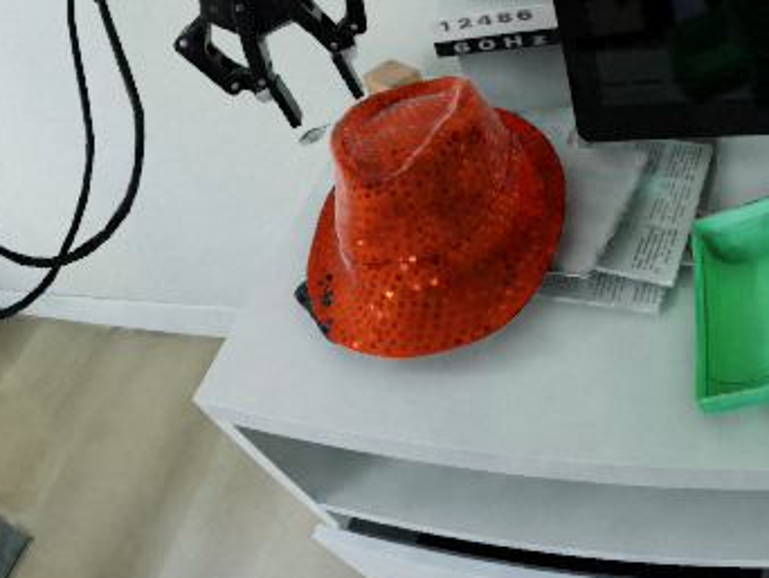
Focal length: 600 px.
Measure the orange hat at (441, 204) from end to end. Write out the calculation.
Actual size ≈ 20.3 cm
Edge pixels: (415, 357), (464, 79)
Apparent size = √((464 − 415)² + (357 − 79)²) = 282 px
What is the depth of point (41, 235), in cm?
137.6
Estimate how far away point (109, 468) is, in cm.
119.9
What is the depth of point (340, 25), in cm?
39.3
